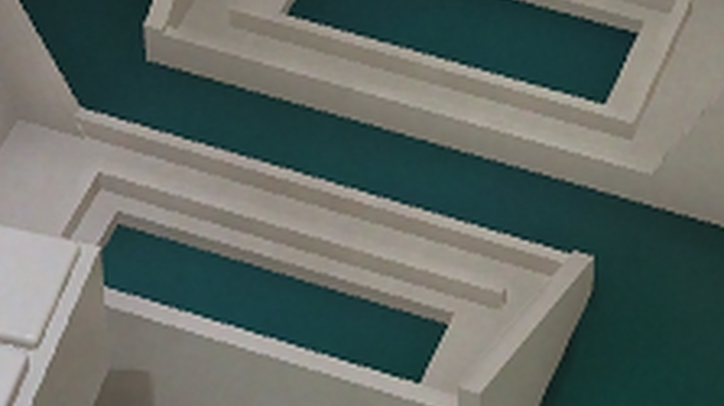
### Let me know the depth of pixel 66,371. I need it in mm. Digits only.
460

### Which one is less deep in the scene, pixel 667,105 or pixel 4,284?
pixel 4,284

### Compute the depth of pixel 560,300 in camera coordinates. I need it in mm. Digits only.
508

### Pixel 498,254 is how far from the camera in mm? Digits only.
526

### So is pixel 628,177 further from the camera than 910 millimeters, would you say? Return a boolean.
false

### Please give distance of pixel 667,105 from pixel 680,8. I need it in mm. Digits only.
17

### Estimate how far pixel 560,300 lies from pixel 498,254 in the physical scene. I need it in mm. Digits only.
21

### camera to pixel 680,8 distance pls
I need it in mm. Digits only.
554

